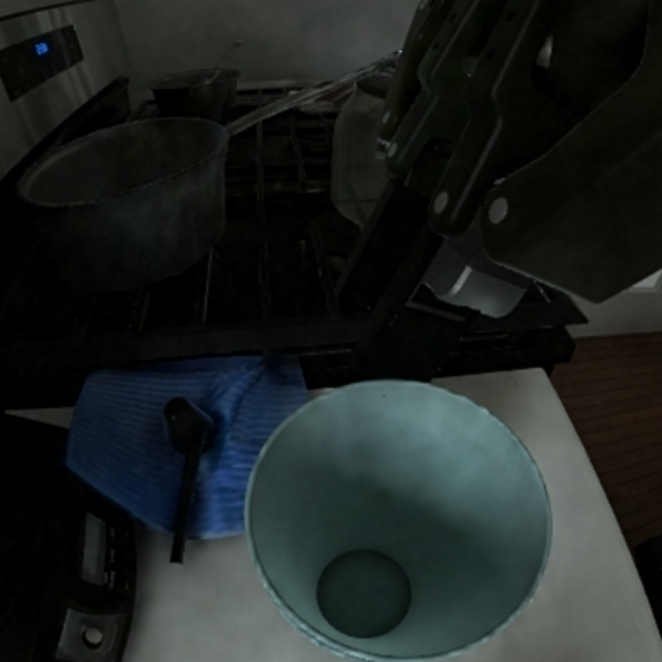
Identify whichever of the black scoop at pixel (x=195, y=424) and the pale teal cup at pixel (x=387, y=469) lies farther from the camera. The black scoop
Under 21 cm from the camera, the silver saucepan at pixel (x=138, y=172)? No
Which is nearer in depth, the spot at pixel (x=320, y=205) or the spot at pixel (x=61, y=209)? The spot at pixel (x=61, y=209)
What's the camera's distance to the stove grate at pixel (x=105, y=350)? About 29.2 cm
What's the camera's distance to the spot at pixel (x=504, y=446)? About 13.1 cm
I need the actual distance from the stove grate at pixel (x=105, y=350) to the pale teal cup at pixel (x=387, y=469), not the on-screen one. About 22.8 cm
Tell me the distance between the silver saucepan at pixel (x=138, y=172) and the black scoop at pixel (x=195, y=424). About 31.3 cm
